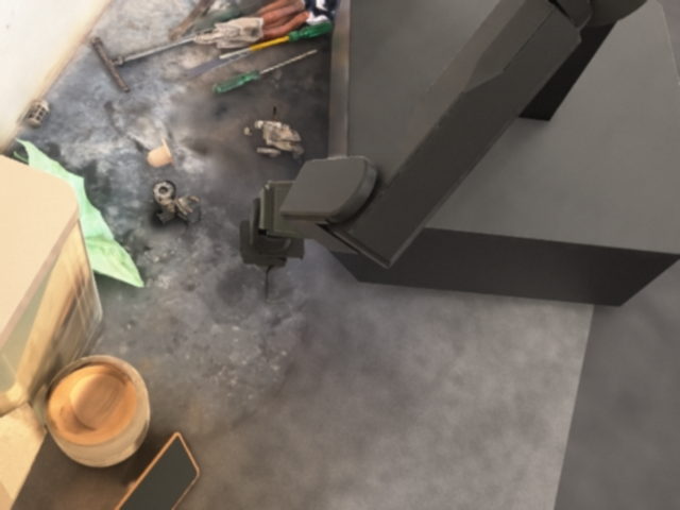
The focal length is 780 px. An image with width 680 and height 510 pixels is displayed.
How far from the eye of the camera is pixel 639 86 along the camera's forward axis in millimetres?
1379

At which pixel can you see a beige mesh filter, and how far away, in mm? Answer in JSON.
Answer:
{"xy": [40, 107], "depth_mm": 1403}

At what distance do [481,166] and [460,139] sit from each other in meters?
0.41

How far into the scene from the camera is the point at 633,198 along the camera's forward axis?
49.73 inches

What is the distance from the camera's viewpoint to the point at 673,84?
4.582ft

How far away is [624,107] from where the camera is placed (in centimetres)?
135.0

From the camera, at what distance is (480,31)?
2.813 feet

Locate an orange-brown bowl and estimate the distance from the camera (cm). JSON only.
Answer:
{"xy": [74, 418], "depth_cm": 107.3}

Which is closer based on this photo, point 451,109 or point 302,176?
point 451,109

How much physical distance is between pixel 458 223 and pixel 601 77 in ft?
1.42

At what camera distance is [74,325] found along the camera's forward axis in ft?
3.77

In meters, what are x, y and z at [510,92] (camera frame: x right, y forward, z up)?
(0.183, 0.834, 0.174)

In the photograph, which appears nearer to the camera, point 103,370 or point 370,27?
point 103,370

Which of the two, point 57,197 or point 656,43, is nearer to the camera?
point 57,197

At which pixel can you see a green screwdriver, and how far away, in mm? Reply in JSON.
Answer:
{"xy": [289, 36], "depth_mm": 1595}

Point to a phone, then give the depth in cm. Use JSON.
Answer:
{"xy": [160, 492], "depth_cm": 116.0}

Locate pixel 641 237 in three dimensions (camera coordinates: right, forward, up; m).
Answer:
(0.476, 1.230, 0.028)

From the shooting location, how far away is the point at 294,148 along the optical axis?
1.44 m

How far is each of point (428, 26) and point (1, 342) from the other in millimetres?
874

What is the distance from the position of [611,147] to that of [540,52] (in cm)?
54.0

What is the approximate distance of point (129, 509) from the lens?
1.14 metres
